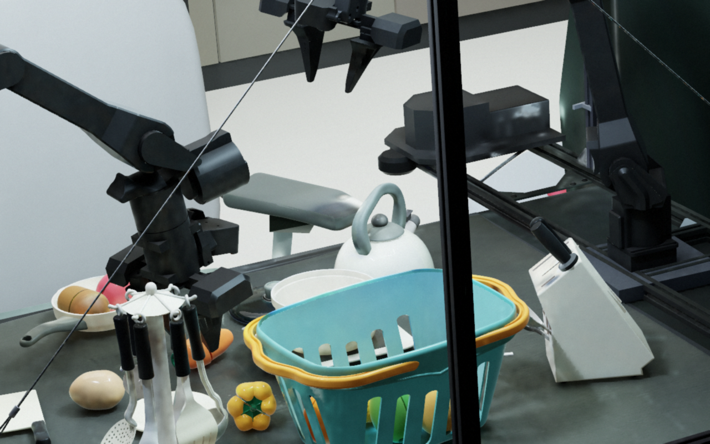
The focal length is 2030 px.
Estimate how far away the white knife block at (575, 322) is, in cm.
214.9
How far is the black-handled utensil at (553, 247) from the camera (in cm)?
213.7
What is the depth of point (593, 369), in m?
2.145
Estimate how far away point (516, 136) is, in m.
2.864
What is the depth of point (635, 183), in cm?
233.7
